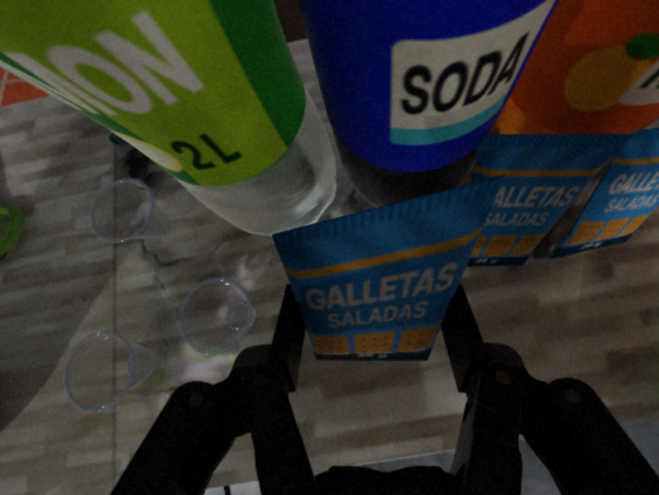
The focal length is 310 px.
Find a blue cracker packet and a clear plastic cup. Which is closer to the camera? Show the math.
Blue cracker packet: pixel (400, 304), depth ≈ 12.0 cm
Clear plastic cup: pixel (218, 325), depth ≈ 24.3 cm
Compare the depths: 12.0 < 24.3
Closer to the camera: blue cracker packet
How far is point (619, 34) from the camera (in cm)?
12.3
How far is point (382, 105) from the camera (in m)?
0.122
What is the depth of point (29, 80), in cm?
8.8
